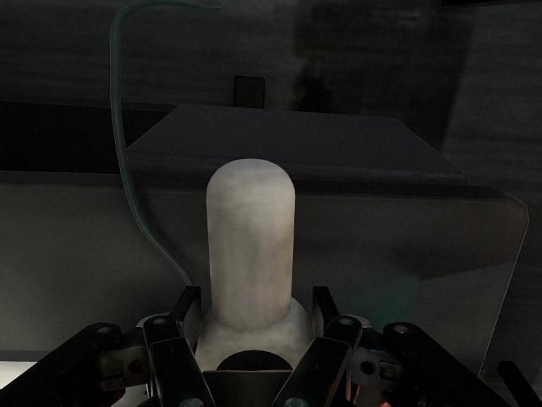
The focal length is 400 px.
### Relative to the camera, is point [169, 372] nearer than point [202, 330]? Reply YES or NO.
YES

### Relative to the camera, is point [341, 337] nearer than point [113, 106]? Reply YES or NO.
YES

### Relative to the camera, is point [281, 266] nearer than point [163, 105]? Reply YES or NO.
YES

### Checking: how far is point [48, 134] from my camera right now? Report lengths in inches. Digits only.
33.1

